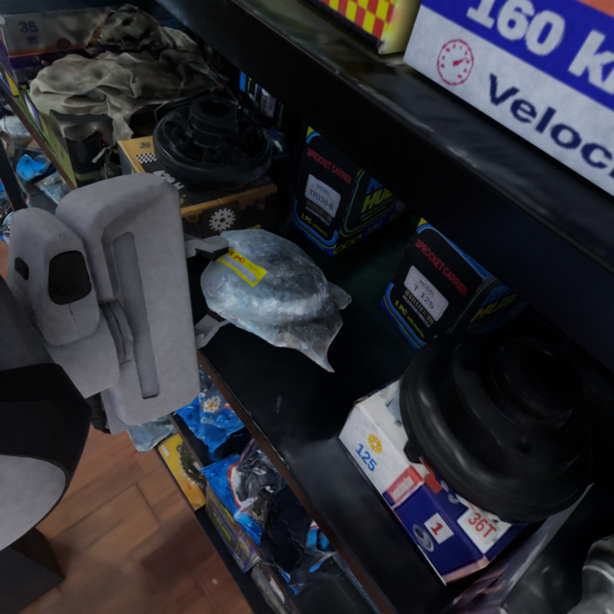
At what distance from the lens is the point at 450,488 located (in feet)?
0.971

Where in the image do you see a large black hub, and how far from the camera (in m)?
[536,420], 0.271 m

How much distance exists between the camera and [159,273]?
0.329 meters

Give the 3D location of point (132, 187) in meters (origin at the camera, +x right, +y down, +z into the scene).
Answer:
(-0.115, -0.079, 0.296)

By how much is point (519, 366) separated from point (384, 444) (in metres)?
0.112

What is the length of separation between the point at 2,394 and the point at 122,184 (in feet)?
0.622

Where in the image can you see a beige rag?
(114, 83)

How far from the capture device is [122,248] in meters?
0.304

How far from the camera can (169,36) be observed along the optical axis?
0.564 meters

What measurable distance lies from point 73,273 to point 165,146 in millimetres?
226

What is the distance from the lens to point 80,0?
521 mm

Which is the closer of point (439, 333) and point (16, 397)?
point (16, 397)

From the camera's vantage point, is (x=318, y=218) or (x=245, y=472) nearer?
(x=318, y=218)

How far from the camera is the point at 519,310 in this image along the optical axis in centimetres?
50.4

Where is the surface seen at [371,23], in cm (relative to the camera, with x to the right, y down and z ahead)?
(2.3, -10.3, 16.3)

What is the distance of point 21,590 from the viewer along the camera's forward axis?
1062 mm

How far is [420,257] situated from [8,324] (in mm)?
336

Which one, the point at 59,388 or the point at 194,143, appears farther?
the point at 194,143

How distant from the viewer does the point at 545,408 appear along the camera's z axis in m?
0.261

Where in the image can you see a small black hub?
(207, 147)
